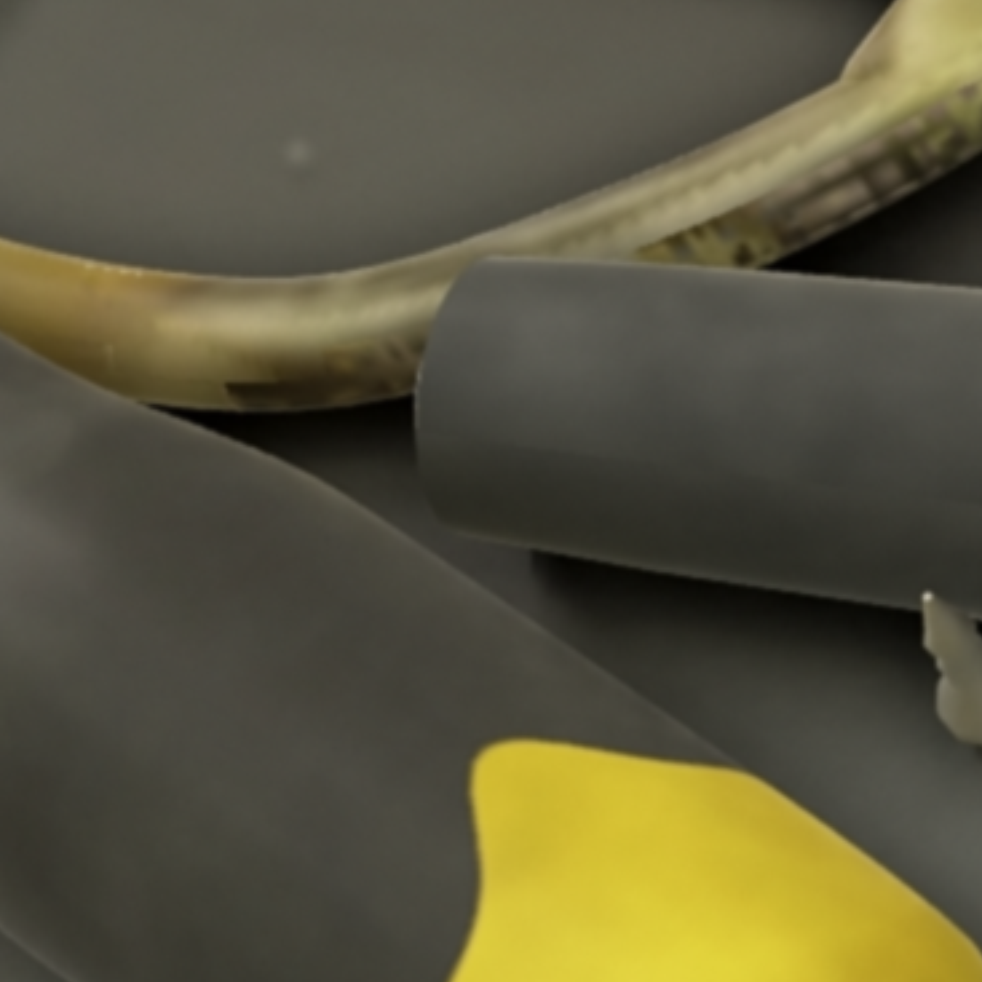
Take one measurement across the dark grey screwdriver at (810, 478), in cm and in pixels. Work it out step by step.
Real size ≈ 2.1 cm
Endpoints: (802, 593), (827, 275)
Size in the image = √((827 − 802)² + (593 − 275)²) = 319 px
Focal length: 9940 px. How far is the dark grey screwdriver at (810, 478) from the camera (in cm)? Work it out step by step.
Distance from the camera = focal length × real size / size in the image = 9940 × 2.1 / 319 = 65.4 cm
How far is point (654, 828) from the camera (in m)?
0.624
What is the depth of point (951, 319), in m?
0.649
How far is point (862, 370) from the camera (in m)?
0.648
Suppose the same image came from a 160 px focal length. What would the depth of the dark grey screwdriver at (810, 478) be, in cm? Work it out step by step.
Distance from the camera = focal length × real size / size in the image = 160 × 2.1 / 319 = 1.1 cm
